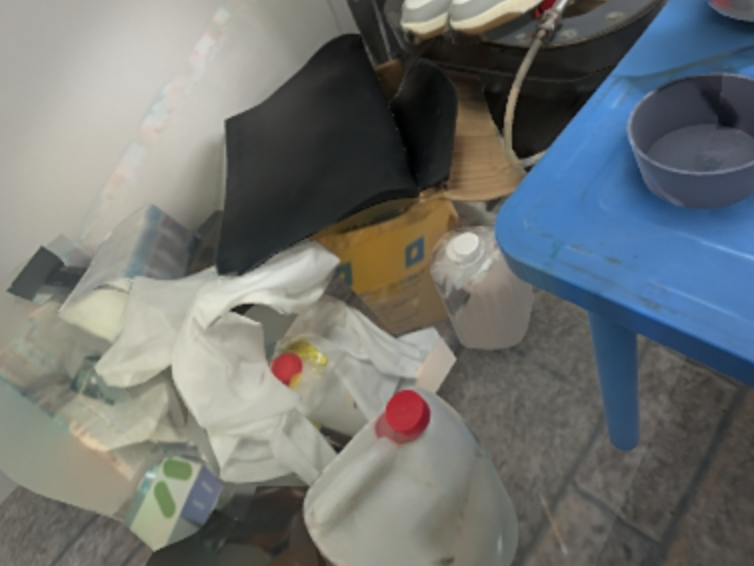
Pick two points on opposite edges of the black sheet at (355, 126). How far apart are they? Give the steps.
Physical size ≈ 36.7 cm
Opposite edges: (226, 184), (453, 83)
Apparent size = √((453 - 226)² + (184 - 83)²) = 248 px
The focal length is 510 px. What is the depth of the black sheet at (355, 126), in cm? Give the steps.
Distance from the camera = focal length × physical size / apparent size = 510 × 36.7 / 248 = 75.5 cm
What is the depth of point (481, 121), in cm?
72.4
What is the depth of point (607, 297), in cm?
27.7
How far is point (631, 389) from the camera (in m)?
0.49
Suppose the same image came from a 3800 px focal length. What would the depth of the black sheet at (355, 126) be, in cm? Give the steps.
Distance from the camera = focal length × physical size / apparent size = 3800 × 36.7 / 248 = 562.3 cm
